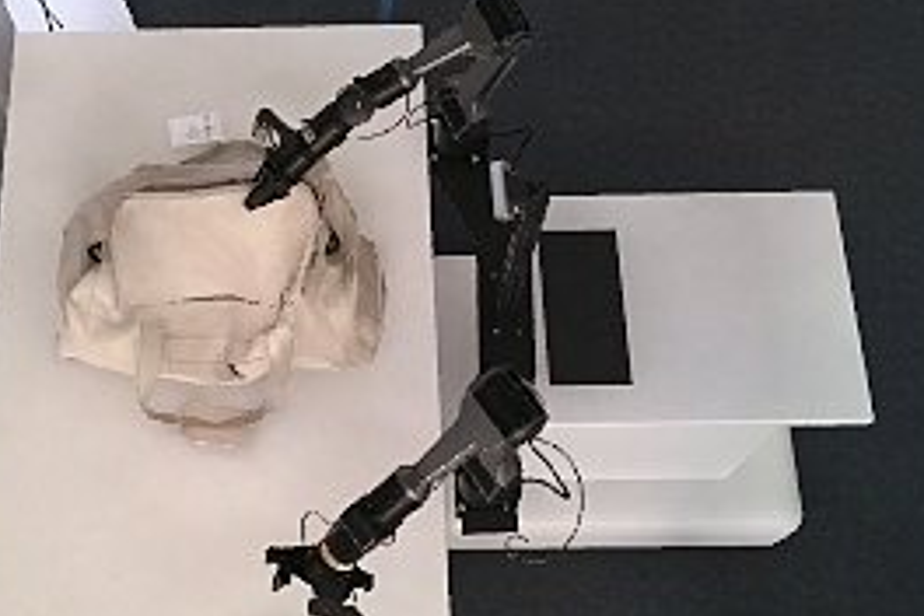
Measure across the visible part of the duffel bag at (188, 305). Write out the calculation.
True size ~ 47.5 cm
Edges: (98, 364), (349, 203)
Apparent size = sqrt((349 - 98)**2 + (364 - 203)**2) = 298 px
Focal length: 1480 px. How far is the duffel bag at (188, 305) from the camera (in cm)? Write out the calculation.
Depth = focal length * true size / apparent size = 1480 * 47.5 / 298 = 235.9 cm
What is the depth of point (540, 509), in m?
2.81
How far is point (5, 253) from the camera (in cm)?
252.8
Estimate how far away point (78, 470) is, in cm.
236.2
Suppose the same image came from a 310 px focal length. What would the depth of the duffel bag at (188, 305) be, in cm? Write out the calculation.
Depth = focal length * true size / apparent size = 310 * 47.5 / 298 = 49.4 cm
